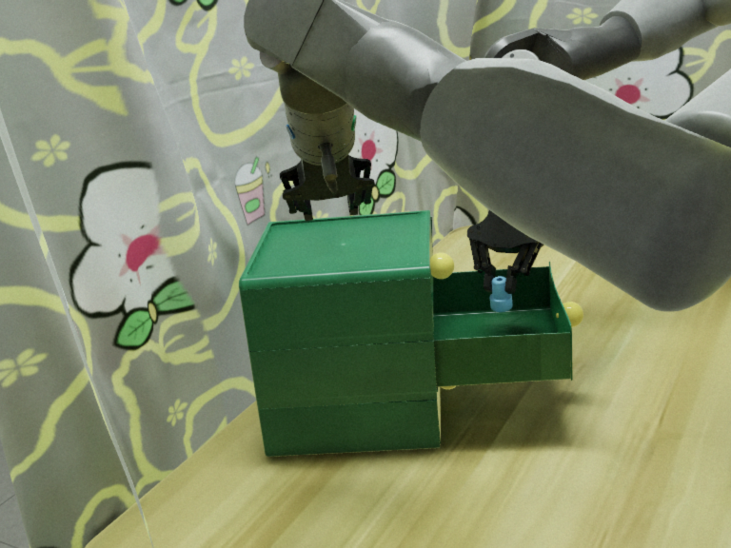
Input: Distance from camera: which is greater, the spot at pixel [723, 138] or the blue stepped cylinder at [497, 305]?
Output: blue stepped cylinder at [497, 305]
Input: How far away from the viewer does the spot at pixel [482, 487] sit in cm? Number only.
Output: 93.0
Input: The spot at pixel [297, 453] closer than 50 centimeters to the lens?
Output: Nope.
